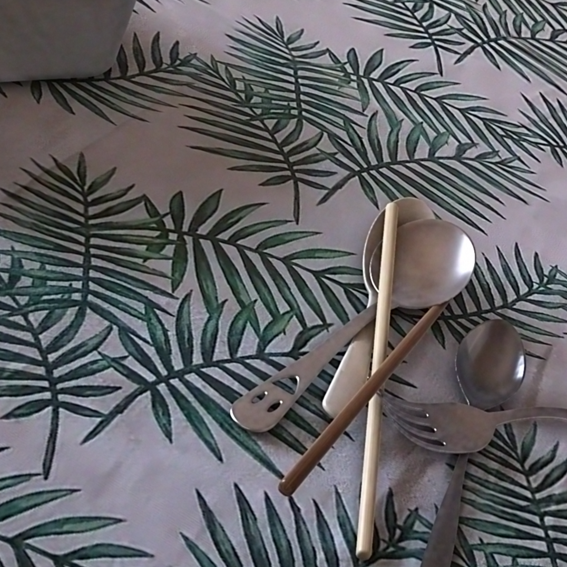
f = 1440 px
Point column 173, row 12 appears at a camera distance of 0.77m.
Of the steel spoon at column 496, row 377 and the brown wooden chopstick at column 287, row 490, the one sitting further away is the steel spoon.
The image puts the steel fork at column 469, row 420 at a depth of 0.58m.
The distance from the steel fork at column 469, row 420 to the steel spoon at column 496, row 377 is 0.04m.
The estimated depth of point column 166, row 215 from the camera is 0.63m.
